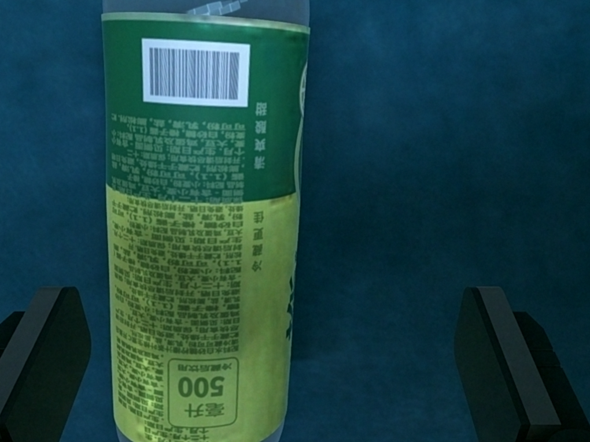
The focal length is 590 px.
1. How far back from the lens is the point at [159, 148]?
Roughly 16.3 cm.
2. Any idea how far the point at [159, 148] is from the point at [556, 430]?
approx 11.6 cm
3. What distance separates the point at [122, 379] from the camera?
Roughly 19.0 cm.
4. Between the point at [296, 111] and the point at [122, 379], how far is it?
roughly 10.1 cm
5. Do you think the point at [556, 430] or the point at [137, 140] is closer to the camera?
The nearer one is the point at [556, 430].
